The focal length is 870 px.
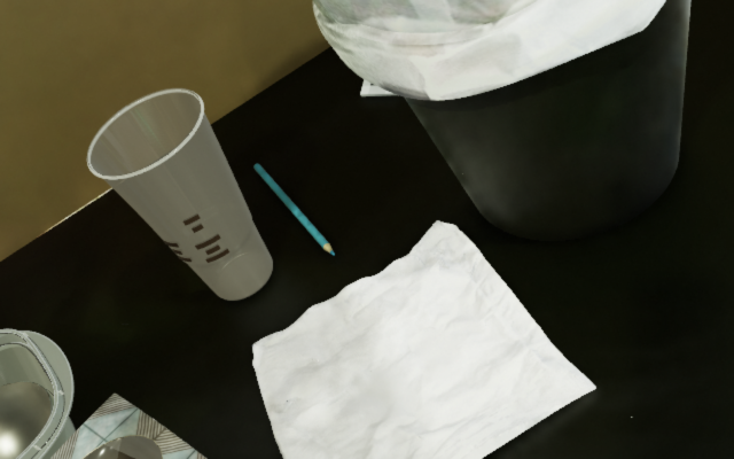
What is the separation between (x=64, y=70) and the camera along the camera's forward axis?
2.808ft

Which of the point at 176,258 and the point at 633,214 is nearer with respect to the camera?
the point at 633,214

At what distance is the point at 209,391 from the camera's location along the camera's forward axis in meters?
0.69

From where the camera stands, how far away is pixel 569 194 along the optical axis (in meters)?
0.61

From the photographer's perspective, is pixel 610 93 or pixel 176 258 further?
pixel 176 258

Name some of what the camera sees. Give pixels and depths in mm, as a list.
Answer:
- tall cup (224, 248): 697 mm
- crumpled white napkin (435, 362): 625 mm
- blue writing utensil (323, 241): 751 mm

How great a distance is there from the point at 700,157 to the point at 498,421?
0.887 ft

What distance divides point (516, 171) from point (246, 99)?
1.470ft

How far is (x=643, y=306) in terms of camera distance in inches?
23.60

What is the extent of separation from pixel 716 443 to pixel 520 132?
0.22m

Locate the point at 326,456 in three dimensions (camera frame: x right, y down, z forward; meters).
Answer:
(-0.028, 0.158, 0.607)

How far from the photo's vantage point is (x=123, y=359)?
0.75 m

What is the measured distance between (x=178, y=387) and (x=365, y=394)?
170 millimetres

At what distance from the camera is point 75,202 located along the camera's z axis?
933 mm

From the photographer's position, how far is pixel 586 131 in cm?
56.4

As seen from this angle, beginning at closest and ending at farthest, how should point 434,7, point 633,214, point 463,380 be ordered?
1. point 434,7
2. point 463,380
3. point 633,214

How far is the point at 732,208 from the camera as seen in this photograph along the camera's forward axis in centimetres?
63.0

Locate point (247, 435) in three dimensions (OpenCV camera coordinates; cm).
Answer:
(-8.9, 15.3, 64.6)
